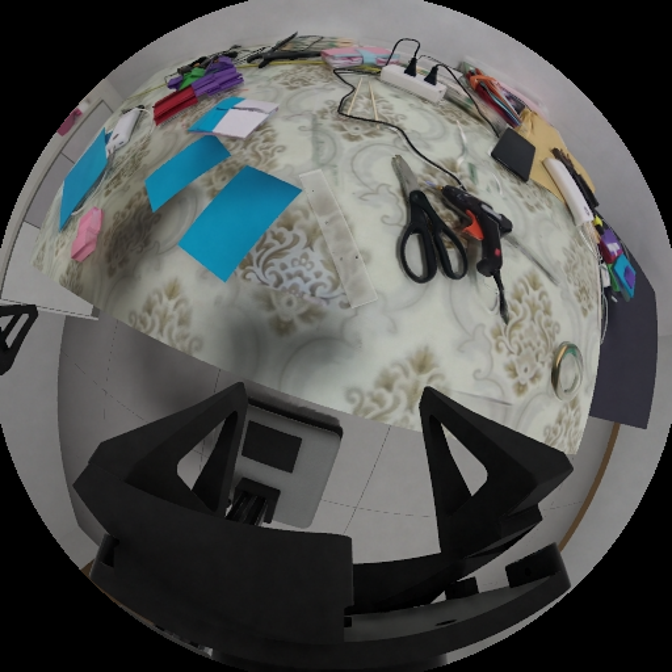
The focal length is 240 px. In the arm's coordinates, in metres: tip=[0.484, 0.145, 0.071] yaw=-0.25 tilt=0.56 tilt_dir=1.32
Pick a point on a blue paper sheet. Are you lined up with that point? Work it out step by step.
Blue paper sheet: pixel (243, 225)
Going straight down, the gripper lands at: (333, 372)
Gap right in the image ≈ -0.115 m
Gap up in the image ≈ 0.170 m
Image right, in the arm's axes = (cos(yaw), sin(yaw)) = (cos(-0.25), sin(-0.25)) = (0.969, -0.247)
Image up, in the arm's axes = (-sin(yaw), cos(yaw)) = (0.247, 0.969)
Move = gap right * image right + gap up * image up = -0.115 * (0.969, -0.247) + 0.170 * (0.247, 0.969) = (-0.069, 0.193) m
Target = tip + move = (0.484, 0.145) + (-0.069, 0.193) = (0.415, 0.338) m
Length of the move = sqrt((-0.069)^2 + 0.193^2) = 0.205 m
Lined up (within 0.02 m)? 0.205 >= 0.02, so no
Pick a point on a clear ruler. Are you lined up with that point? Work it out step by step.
Clear ruler: pixel (362, 289)
Going straight down, the gripper lands at: (333, 372)
Gap right in the image ≈ 0.029 m
Gap up in the image ≈ 0.088 m
Image right, in the arm's axes = (cos(yaw), sin(yaw)) = (cos(-0.25), sin(-0.25)) = (0.969, -0.247)
Image up, in the arm's axes = (-sin(yaw), cos(yaw)) = (0.247, 0.969)
Move = gap right * image right + gap up * image up = 0.029 * (0.969, -0.247) + 0.088 * (0.247, 0.969) = (0.050, 0.078) m
Target = tip + move = (0.484, 0.145) + (0.050, 0.078) = (0.534, 0.223) m
Length of the move = sqrt(0.050^2 + 0.078^2) = 0.093 m
Lined up (within 0.02 m)? 0.093 >= 0.02, so no
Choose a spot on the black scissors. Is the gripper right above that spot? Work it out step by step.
Black scissors: pixel (419, 223)
Going straight down, the gripper lands at: (333, 372)
Gap right in the image ≈ 0.095 m
Gap up in the image ≈ 0.171 m
Image right, in the arm's axes = (cos(yaw), sin(yaw)) = (cos(-0.25), sin(-0.25)) = (0.969, -0.247)
Image up, in the arm's axes = (-sin(yaw), cos(yaw)) = (0.247, 0.969)
Move = gap right * image right + gap up * image up = 0.095 * (0.969, -0.247) + 0.171 * (0.247, 0.969) = (0.134, 0.142) m
Target = tip + move = (0.484, 0.145) + (0.134, 0.142) = (0.618, 0.287) m
Length of the move = sqrt(0.134^2 + 0.142^2) = 0.195 m
Lined up (within 0.02 m)? 0.195 >= 0.02, so no
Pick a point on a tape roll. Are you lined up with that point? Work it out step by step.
Tape roll: pixel (570, 397)
Going straight down, the gripper lands at: (333, 372)
Gap right in the image ≈ 0.374 m
Gap up in the image ≈ -0.048 m
Image right, in the arm's axes = (cos(yaw), sin(yaw)) = (cos(-0.25), sin(-0.25)) = (0.969, -0.247)
Image up, in the arm's axes = (-sin(yaw), cos(yaw)) = (0.247, 0.969)
Move = gap right * image right + gap up * image up = 0.374 * (0.969, -0.247) + (-0.048) * (0.247, 0.969) = (0.351, -0.139) m
Target = tip + move = (0.484, 0.145) + (0.351, -0.139) = (0.835, 0.006) m
Length of the move = sqrt(0.351^2 + (-0.139)^2) = 0.378 m
Lined up (within 0.02 m)? 0.378 >= 0.02, so no
